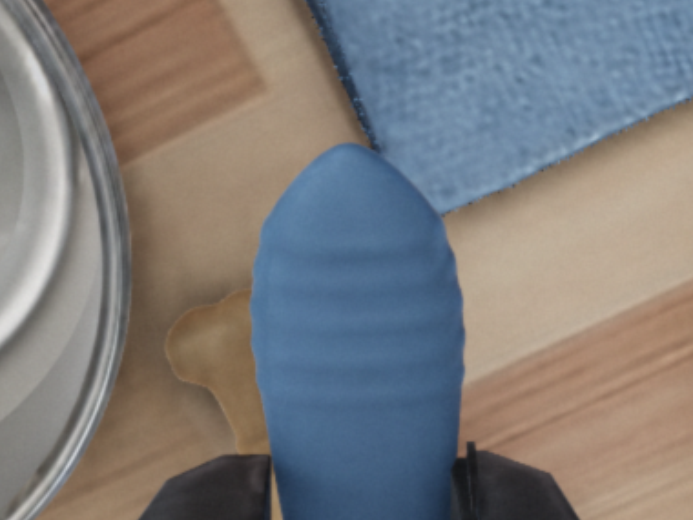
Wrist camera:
Work out whether the spot at column 548, row 13 or the spoon at column 383, row 509 is the more distant one. spot at column 548, row 13
Give me the depth of the spot at column 407, row 108. Answer in cm. Leave out the unit. 20.9
Distance to the spot at column 628, row 314 exceeds distance to the spot at column 351, row 214 by how much (cm)? Leave out the unit. 10.1
Would you say the spot at column 358, row 320 sits under 10 centimetres away from the camera? Yes or no? no
The spot at column 688, row 506 or the spot at column 334, row 480: which one is farther away from the camera? spot at column 688, row 506
Measure the spoon at column 383, row 509 to the spot at column 407, row 108, straight line. Answer in cm. Leave out the unit. 7.4
